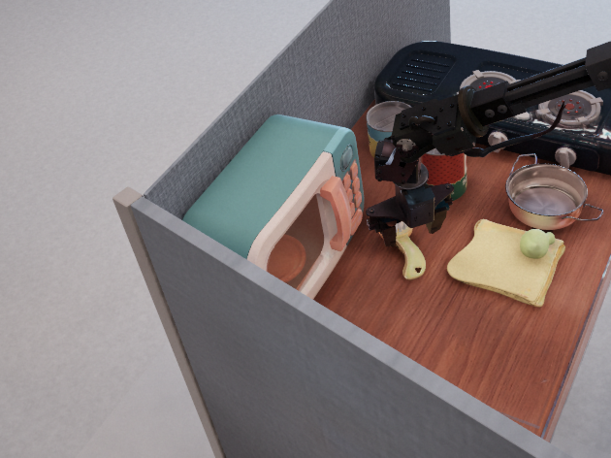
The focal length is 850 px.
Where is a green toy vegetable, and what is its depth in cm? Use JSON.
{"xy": [530, 245], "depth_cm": 96.3}
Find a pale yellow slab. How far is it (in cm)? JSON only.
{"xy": [497, 247], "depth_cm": 99.6}
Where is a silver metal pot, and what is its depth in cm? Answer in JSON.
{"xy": [537, 199], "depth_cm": 106.1}
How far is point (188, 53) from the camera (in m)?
2.73
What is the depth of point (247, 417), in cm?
98.2
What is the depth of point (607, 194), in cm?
105.8
